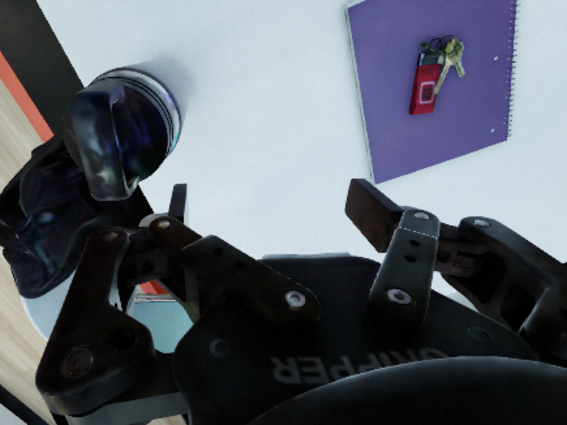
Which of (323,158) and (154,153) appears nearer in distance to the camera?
(154,153)

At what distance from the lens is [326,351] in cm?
7.3

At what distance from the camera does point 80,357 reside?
0.055 metres

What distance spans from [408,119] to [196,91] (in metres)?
0.317

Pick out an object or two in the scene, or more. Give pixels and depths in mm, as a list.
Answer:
- water bottle [168, 94]: 209 mm
- spiral notebook [421, 5]: 407 mm
- keys [454, 51]: 443 mm

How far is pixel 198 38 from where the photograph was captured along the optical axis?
1.170 feet

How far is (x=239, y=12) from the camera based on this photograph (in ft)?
1.171

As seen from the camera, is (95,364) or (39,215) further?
(39,215)

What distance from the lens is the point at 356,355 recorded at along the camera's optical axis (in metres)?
0.073

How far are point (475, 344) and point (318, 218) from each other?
0.474m

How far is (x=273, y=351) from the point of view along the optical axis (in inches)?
2.76

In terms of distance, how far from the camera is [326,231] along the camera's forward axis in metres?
0.575

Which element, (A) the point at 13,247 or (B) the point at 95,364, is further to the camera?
(A) the point at 13,247

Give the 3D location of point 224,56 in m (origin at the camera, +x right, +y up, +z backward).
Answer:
(-0.086, 0.216, -0.378)

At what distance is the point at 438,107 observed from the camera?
1.598 ft

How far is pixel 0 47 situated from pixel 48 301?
38.39 inches

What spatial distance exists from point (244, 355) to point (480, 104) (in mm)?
552

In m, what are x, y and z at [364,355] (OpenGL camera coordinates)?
(0.015, -0.031, -0.074)
